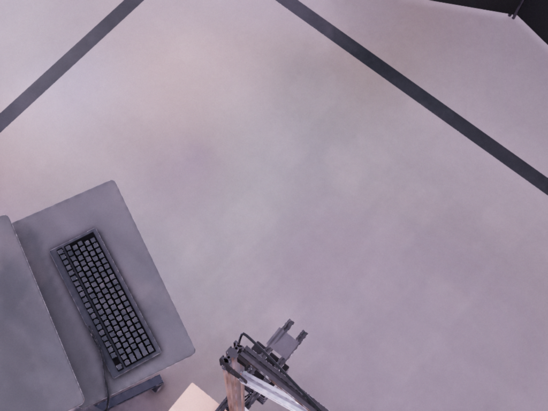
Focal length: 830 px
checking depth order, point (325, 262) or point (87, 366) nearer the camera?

Point (87, 366).

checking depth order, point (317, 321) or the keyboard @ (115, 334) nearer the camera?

The keyboard @ (115, 334).

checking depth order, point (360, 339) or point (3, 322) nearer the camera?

Point (3, 322).

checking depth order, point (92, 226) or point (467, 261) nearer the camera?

Point (92, 226).

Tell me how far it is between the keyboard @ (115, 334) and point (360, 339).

1.26 m.

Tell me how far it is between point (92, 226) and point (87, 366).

0.43 m.

